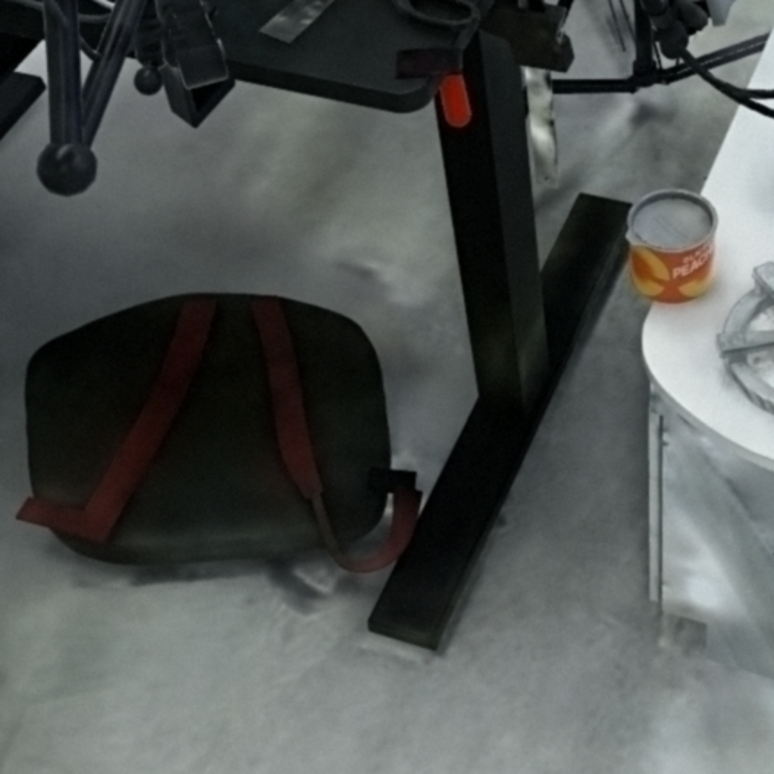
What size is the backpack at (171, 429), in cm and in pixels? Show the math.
Real size ≈ 37.6 cm
Opposite edges: (26, 425), (388, 435)
Size in pixels = √((388 − 26)² + (435 − 425)²) = 362 px
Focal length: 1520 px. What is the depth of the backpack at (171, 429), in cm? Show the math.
Distance from the camera = focal length × real size / size in pixels = 1520 × 37.6 / 362 = 157.9 cm
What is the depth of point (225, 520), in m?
1.466
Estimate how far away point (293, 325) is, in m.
1.632
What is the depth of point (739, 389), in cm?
106.5
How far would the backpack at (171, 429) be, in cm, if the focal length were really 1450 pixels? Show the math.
Distance from the camera = focal length × real size / size in pixels = 1450 × 37.6 / 362 = 150.6 cm
